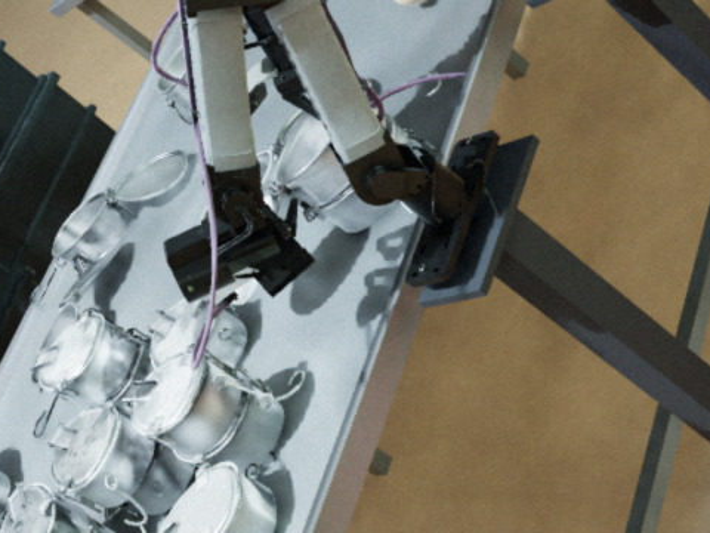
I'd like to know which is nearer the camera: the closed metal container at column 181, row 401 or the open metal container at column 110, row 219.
the closed metal container
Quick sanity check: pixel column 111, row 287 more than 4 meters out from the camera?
no
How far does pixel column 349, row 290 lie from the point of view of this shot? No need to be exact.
around 1.8 meters
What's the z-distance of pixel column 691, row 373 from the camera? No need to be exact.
around 1.7 meters
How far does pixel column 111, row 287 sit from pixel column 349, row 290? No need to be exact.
around 0.7 meters
